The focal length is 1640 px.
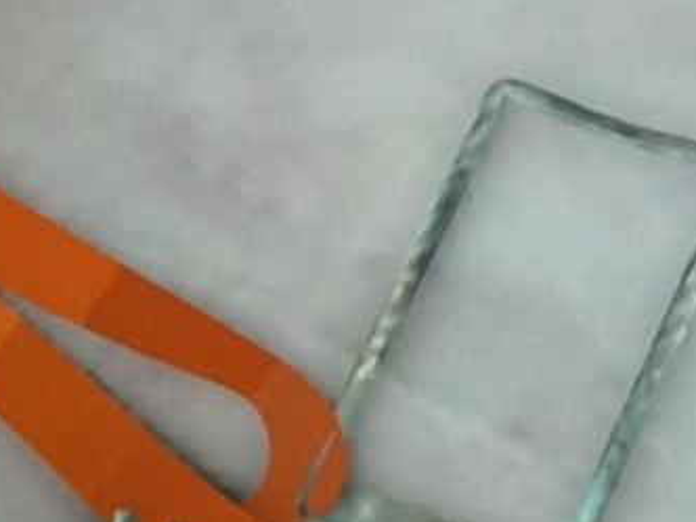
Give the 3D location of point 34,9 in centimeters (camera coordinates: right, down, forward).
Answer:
(-6.3, -5.1, 34.3)

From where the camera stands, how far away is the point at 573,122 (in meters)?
0.31

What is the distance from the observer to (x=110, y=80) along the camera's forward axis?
0.33 metres

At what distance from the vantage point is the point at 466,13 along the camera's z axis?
32.9cm

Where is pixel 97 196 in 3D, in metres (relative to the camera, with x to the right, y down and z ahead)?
(-0.048, -0.012, 0.324)

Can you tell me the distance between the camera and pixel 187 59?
33.4cm

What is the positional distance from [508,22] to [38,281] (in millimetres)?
104

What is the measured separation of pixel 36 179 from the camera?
0.33m

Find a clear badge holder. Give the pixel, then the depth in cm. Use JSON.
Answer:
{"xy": [571, 275], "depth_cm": 30.2}

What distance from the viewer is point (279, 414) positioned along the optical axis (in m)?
0.30

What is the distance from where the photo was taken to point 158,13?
1.111ft

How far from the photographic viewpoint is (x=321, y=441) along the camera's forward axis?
11.59 inches

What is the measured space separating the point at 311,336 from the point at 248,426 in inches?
0.81
